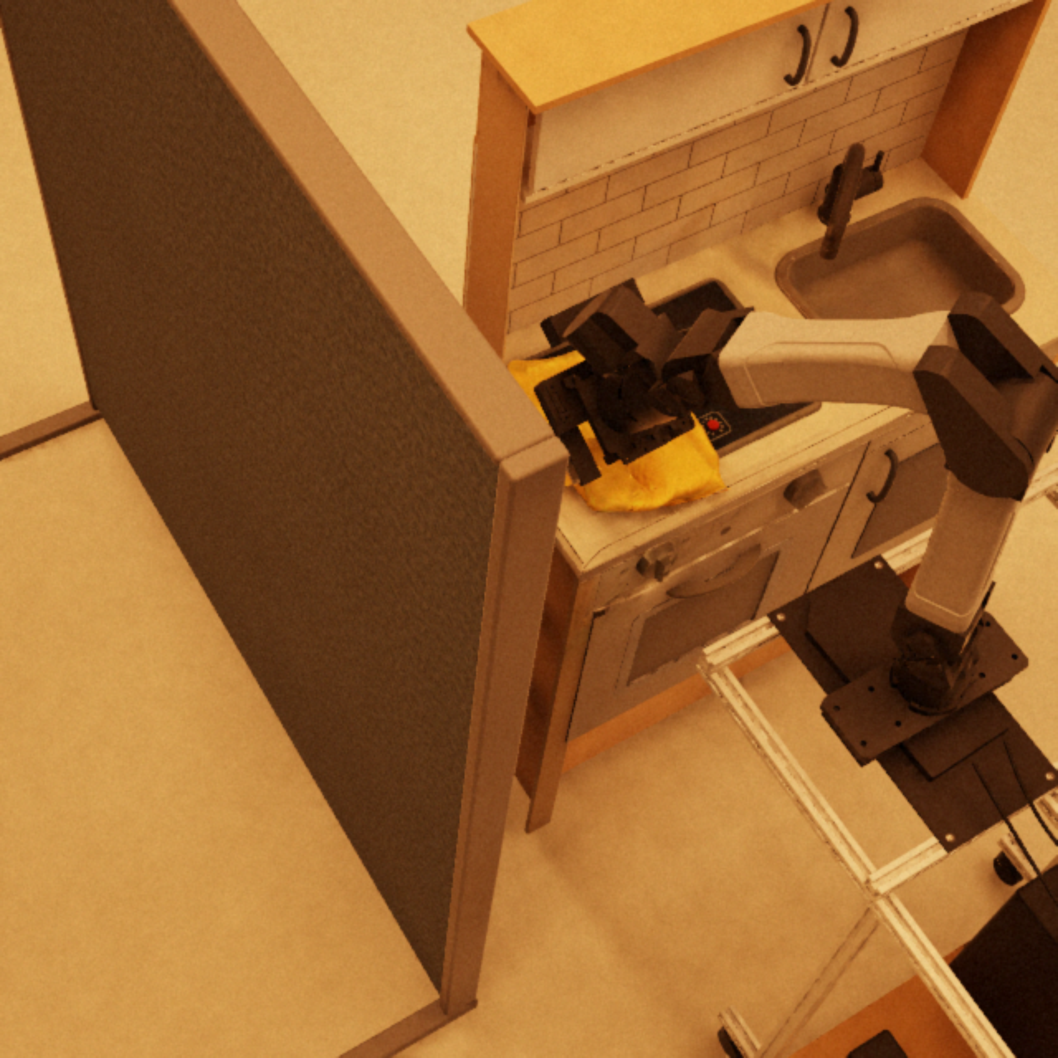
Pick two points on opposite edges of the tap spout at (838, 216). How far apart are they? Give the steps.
Real size ≈ 12.7 cm
Endpoints: (827, 259), (858, 142)
Apparent size = √((858 − 827)² + (259 − 142)²) = 121 px
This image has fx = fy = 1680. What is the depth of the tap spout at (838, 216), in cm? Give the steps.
Depth = focal length × real size / apparent size = 1680 × 12.7 / 121 = 176.3 cm
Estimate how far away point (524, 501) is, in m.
1.075
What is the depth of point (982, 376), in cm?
120.0
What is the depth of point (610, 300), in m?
1.388
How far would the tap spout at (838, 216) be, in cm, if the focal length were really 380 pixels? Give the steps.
Depth = focal length × real size / apparent size = 380 × 12.7 / 121 = 39.9 cm
